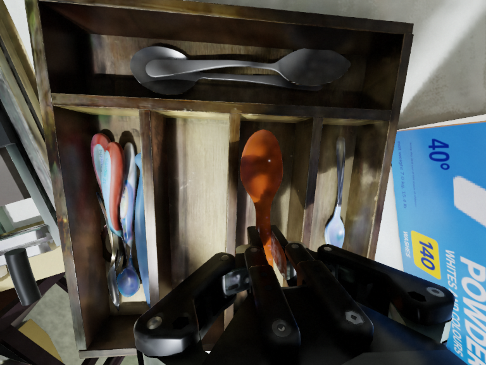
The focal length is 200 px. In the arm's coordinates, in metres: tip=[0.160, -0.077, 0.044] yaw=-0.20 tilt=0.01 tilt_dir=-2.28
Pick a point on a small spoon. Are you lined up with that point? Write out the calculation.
Small spoon: pixel (331, 229)
Spot straight below the gripper: (253, 214)
Gap right in the image: about 0.090 m
Gap up in the image: about -0.023 m
Image right, in the arm's axes = (cos(yaw), sin(yaw)) = (cos(-0.20), sin(-0.20)) = (0.980, -0.199)
Image up, in the arm's axes = (-sin(yaw), cos(yaw)) = (0.199, 0.980)
Move = gap right * image right + gap up * image up = 0.090 * (0.980, -0.199) + (-0.023) * (0.199, 0.980) = (0.084, -0.040) m
Target = tip + move = (0.160, -0.077) + (0.084, -0.040) = (0.244, -0.117) m
Length of the move = sqrt(0.084^2 + (-0.040)^2) = 0.093 m
Lined up (within 0.02 m)? 0.093 >= 0.02, so no
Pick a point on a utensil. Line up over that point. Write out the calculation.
Utensil: pixel (114, 156)
Spot straight below the gripper: (253, 214)
Gap right in the image: about -0.126 m
Gap up in the image: about 0.070 m
Image right, in the arm's axes = (cos(yaw), sin(yaw)) = (cos(-0.20), sin(-0.20)) = (0.980, -0.199)
Image up, in the arm's axes = (-sin(yaw), cos(yaw)) = (0.199, 0.980)
Move = gap right * image right + gap up * image up = -0.126 * (0.980, -0.199) + 0.070 * (0.199, 0.980) = (-0.110, 0.094) m
Target = tip + move = (0.160, -0.077) + (-0.110, 0.094) = (0.050, 0.017) m
Length of the move = sqrt((-0.110)^2 + 0.094^2) = 0.145 m
Already lined up (within 0.02 m)? 0.145 >= 0.02, so no
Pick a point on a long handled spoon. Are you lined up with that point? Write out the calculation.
Long handled spoon: pixel (326, 63)
Spot straight below the gripper: (253, 214)
Gap right in the image: about 0.076 m
Gap up in the image: about 0.153 m
Image right, in the arm's axes = (cos(yaw), sin(yaw)) = (cos(-0.20), sin(-0.20)) = (0.980, -0.199)
Image up, in the arm's axes = (-sin(yaw), cos(yaw)) = (0.199, 0.980)
Move = gap right * image right + gap up * image up = 0.076 * (0.980, -0.199) + 0.153 * (0.199, 0.980) = (0.105, 0.135) m
Target = tip + move = (0.160, -0.077) + (0.105, 0.135) = (0.265, 0.058) m
Length of the move = sqrt(0.105^2 + 0.135^2) = 0.171 m
Lined up (within 0.02 m)? 0.171 >= 0.02, so no
